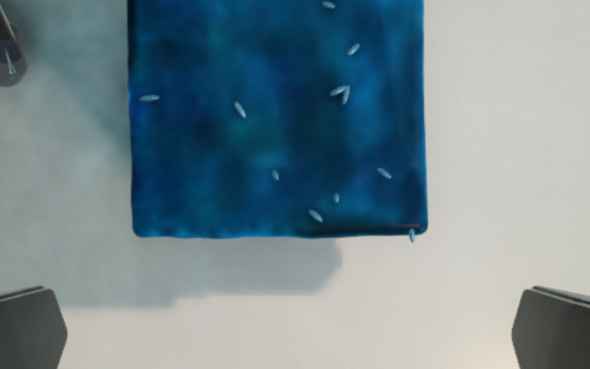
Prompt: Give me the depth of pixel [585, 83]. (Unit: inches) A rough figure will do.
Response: 8

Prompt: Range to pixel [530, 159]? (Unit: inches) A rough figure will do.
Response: 8

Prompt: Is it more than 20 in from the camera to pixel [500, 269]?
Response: no

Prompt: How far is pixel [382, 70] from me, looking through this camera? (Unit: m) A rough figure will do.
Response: 0.13

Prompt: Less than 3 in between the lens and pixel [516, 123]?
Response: no

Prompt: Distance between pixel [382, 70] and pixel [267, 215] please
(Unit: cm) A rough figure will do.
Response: 4

